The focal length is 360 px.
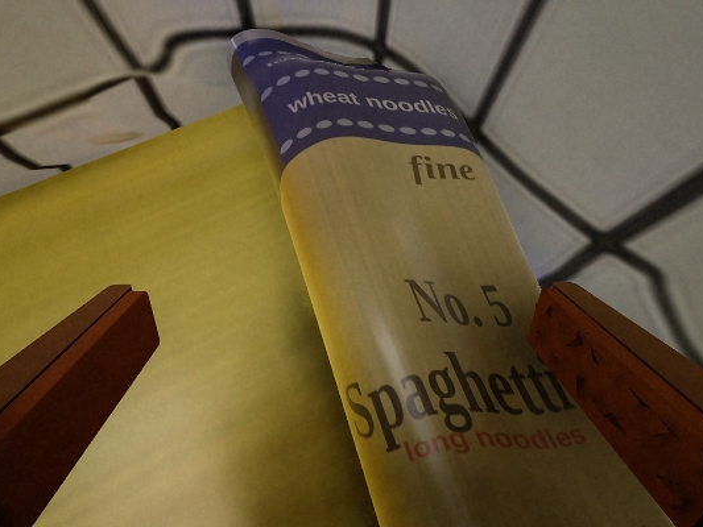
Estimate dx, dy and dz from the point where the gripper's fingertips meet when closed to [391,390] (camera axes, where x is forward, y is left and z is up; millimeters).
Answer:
(11, -11, -18)

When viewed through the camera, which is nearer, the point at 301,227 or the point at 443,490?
the point at 443,490

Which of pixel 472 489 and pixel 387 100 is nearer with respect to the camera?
pixel 472 489

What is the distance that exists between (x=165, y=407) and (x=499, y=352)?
10.5 centimetres

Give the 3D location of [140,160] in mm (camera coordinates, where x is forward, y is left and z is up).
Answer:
(155, 95, 47)

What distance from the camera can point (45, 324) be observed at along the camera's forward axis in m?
0.124

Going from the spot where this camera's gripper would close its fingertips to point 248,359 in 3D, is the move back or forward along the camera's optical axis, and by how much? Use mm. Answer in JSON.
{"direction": "forward", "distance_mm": 55}

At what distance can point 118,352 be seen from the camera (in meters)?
0.055

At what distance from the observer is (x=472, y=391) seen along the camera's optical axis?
0.252 feet

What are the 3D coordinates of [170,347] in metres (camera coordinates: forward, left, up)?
(0.124, 0.065, -0.030)

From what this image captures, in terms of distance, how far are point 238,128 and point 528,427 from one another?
159mm

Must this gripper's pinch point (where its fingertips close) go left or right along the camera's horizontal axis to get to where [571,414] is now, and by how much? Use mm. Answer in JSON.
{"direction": "right", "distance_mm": 48}

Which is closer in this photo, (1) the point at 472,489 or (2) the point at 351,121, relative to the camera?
(1) the point at 472,489

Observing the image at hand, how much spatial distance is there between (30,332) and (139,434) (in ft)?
0.187

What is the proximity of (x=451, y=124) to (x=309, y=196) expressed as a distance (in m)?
0.050

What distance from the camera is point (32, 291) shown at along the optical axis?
0.422 feet

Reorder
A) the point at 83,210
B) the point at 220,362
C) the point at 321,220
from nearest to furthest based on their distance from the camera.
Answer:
1. the point at 321,220
2. the point at 220,362
3. the point at 83,210

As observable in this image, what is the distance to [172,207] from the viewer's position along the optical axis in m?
0.146

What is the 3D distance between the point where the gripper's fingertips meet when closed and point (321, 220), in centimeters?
3.6

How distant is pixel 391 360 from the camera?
3.19 inches

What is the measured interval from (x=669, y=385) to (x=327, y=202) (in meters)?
0.075

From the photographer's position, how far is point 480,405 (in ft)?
0.249

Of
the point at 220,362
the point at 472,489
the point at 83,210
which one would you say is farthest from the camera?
the point at 83,210

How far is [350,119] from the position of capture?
10.5 centimetres

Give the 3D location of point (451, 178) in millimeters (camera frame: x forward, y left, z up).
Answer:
(100, -27, 23)

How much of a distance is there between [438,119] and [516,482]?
0.310ft

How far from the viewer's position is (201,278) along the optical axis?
13.4 centimetres
